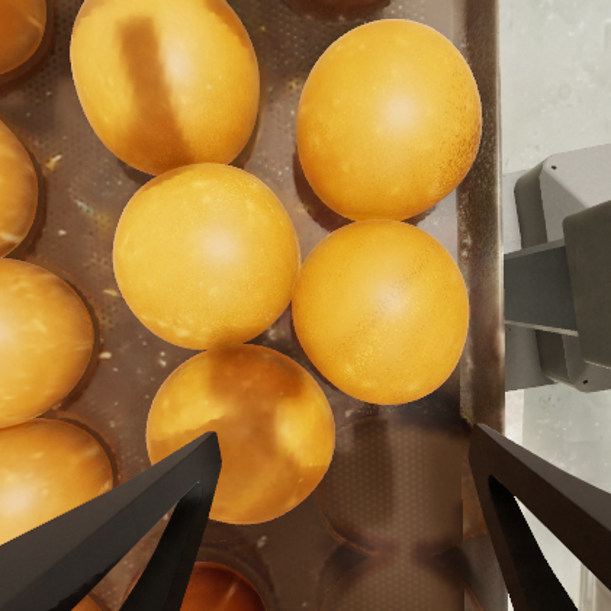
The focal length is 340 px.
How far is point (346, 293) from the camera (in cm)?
15.5
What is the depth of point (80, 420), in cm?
23.0
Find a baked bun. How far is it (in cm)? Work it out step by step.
Pixel: (195, 259)
Edge pixels: (164, 172), (248, 340)
Apparent size = sqrt((248 - 164)^2 + (340 - 172)^2) = 188 px
Physical size: about 9.3 cm
Distance from the camera = focal length * physical size / apparent size = 340 * 9.3 / 188 = 16.8 cm
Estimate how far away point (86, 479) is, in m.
0.20
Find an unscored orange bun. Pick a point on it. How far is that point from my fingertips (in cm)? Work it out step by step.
Where the fingertips would meet: at (343, 443), depth: about 10.9 cm
Unscored orange bun: at (362, 295), depth: about 15.2 cm
Forward = object depth - fingertip depth = 15.2 - 10.9 = 4.3 cm
Right of the fingertips: about 1.0 cm
Down from the fingertips: about -5.0 cm
Total distance = sqrt(forward^2 + right^2 + down^2) = sqrt(4.3^2 + 1.0^2 + (-5.0)^2) = 6.7 cm
